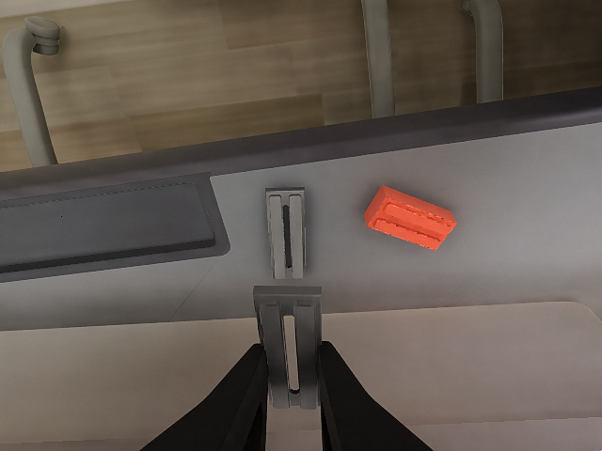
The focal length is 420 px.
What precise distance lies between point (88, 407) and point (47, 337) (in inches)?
2.22

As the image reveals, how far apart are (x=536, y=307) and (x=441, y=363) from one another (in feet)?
0.208

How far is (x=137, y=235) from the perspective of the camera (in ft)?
0.628

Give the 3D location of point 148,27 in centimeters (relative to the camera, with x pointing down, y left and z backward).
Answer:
(-33.4, 25.8, -70.4)

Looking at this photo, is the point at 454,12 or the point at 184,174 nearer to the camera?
the point at 184,174

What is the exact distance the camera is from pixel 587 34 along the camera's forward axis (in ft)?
2.371

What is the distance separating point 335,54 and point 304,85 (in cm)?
7.8

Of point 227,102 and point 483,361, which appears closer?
point 483,361

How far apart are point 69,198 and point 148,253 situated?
40 mm

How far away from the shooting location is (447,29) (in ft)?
2.343

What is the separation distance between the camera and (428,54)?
0.738 m

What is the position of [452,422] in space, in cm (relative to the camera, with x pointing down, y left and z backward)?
(7.5, -5.8, -15.9)

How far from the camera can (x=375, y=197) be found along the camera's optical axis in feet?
0.563

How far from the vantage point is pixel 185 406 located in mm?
171

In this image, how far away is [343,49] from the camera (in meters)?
0.730

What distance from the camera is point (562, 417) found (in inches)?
6.20

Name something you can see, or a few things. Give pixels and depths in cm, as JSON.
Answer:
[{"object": "coral brick", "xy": [388, 202], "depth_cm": 16.4}, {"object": "grey slotted bar", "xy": [273, 335], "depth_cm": 10.1}]
